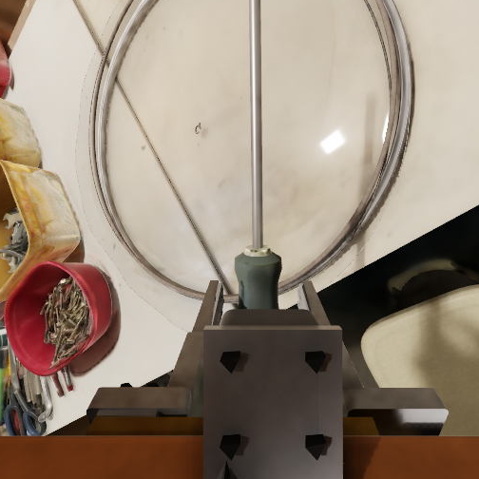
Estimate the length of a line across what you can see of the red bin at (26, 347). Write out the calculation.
Actual span ≈ 14.4 cm
Edge pixels: (25, 273), (86, 349)
Apparent span = √((86 - 25)² + (349 - 273)²) = 97 px
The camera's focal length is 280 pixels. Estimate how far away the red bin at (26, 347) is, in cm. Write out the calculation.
Depth = focal length · actual span / apparent span = 280 · 14.4 / 97 = 41.6 cm
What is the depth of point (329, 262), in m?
0.249
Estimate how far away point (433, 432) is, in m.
0.080
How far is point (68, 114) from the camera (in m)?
0.456
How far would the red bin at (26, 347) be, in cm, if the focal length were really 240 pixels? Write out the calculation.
Depth = focal length · actual span / apparent span = 240 · 14.4 / 97 = 35.6 cm
